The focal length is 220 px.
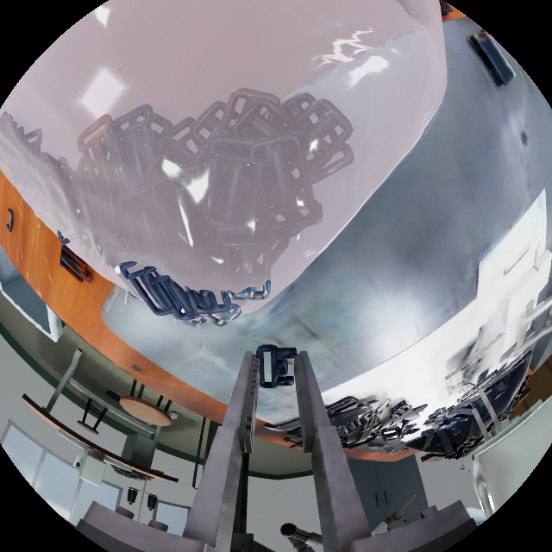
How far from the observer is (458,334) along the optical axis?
6.75 inches

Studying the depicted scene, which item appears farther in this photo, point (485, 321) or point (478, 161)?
point (485, 321)

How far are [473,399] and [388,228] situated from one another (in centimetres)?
48.3

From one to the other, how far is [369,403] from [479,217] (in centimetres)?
21.7

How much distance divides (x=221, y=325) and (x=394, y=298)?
0.12m

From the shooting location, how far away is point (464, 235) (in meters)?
0.12

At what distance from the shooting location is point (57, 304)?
0.516 feet

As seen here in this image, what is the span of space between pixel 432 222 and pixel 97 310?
0.28 m

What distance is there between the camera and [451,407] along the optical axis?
28.7 cm

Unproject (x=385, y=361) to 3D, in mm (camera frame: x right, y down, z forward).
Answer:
(105, 82, 183)

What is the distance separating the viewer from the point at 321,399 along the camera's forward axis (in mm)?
74

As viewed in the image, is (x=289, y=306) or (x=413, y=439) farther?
(x=413, y=439)

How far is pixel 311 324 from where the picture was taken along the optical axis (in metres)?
0.16

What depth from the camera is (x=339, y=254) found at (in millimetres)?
127

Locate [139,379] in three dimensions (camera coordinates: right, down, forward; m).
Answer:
(-0.165, 0.125, 0.214)

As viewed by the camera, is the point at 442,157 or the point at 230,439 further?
the point at 442,157

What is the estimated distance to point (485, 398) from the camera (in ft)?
0.56
